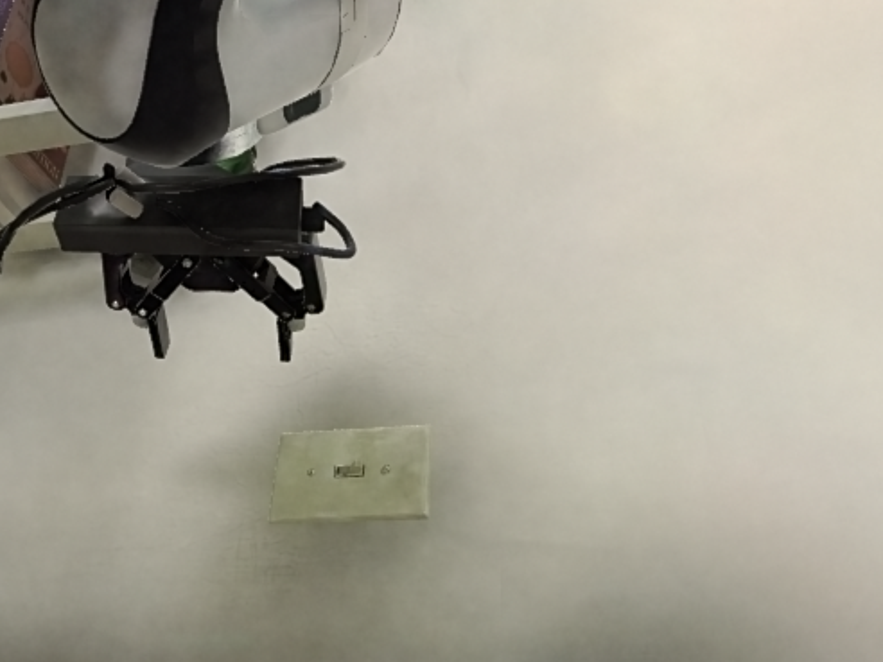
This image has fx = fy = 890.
Before I go further, how long is the light switch at (x=397, y=494)? Tell me briefly. It's 12.4 cm long.
How far away does the light switch at (x=397, y=494) sit from the point where this was shot? Tell me briefly. Estimated at 66.3 cm.
